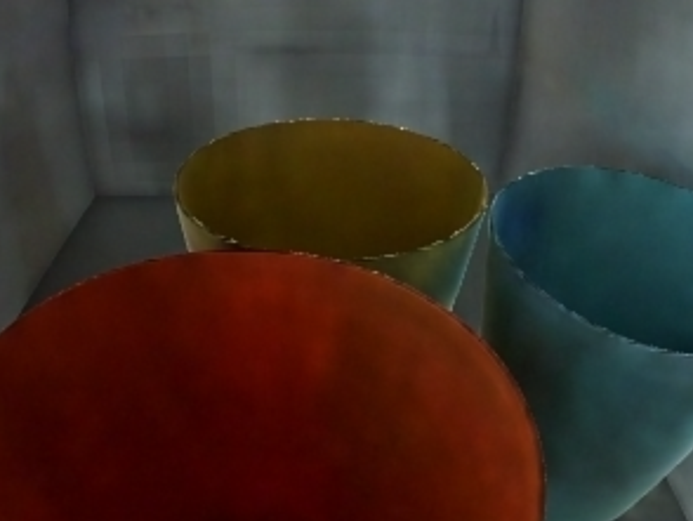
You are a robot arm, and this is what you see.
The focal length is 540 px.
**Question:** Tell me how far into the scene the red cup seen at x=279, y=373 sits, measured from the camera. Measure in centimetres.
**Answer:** Close to 10.5 centimetres.

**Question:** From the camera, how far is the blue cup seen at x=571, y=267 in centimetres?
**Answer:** Maybe 15.4 centimetres.

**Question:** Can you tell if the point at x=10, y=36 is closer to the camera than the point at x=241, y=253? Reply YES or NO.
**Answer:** NO

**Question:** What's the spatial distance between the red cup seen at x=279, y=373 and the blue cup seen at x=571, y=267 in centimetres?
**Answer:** Looks like 9.7 centimetres.

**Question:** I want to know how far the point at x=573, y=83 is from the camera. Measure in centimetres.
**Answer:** Roughly 20.8 centimetres.

